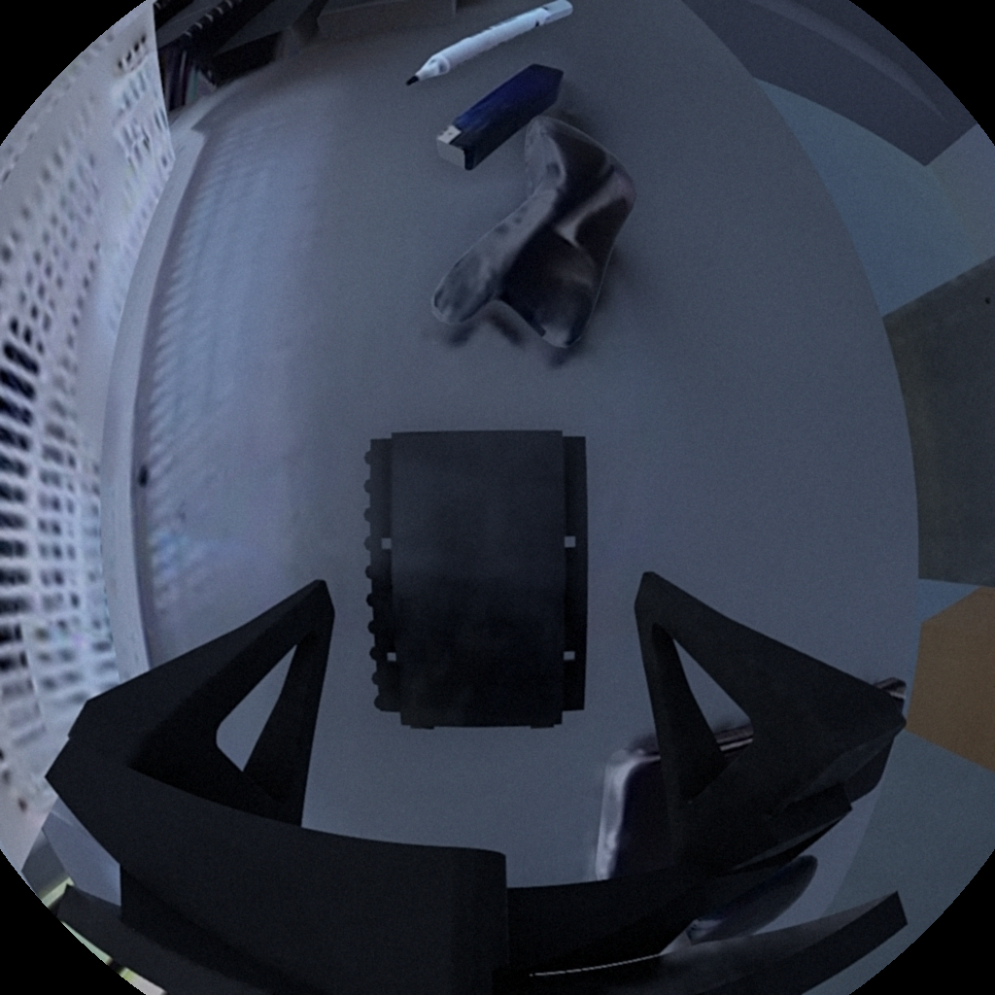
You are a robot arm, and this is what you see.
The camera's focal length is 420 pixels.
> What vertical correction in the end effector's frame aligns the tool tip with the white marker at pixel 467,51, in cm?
up 21.9
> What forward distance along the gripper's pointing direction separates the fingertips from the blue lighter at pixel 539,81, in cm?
12.6
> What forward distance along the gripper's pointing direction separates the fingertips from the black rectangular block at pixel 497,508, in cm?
1.6
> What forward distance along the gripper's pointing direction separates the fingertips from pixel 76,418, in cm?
2.6
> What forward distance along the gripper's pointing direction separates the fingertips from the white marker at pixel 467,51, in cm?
14.8
